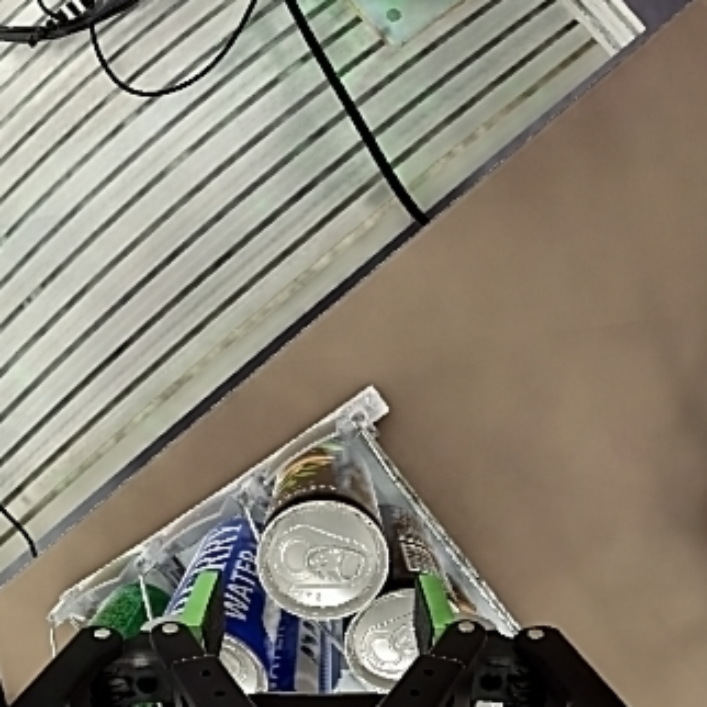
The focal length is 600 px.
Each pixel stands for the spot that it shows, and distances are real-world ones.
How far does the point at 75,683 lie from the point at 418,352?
265 mm

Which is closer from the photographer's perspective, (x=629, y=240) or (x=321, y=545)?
(x=321, y=545)

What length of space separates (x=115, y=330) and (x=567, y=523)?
37.6cm

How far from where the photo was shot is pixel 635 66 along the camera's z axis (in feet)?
1.12

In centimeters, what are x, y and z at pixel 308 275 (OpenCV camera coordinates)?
(-3.6, -6.3, 48.0)

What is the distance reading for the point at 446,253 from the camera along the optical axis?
345 mm

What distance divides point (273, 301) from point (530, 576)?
28.4 centimetres

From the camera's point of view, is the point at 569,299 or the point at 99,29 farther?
the point at 99,29

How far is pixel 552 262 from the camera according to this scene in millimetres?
348

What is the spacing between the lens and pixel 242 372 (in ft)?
4.07

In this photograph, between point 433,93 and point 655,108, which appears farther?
point 433,93

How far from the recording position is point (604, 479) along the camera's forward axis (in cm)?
36.1

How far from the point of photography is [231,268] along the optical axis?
0.47 meters

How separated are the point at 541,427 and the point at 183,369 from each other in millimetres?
284

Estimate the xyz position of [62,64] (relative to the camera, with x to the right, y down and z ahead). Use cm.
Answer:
(-26.0, -25.8, 45.4)

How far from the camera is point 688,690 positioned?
0.38m

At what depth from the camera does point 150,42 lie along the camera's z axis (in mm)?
455
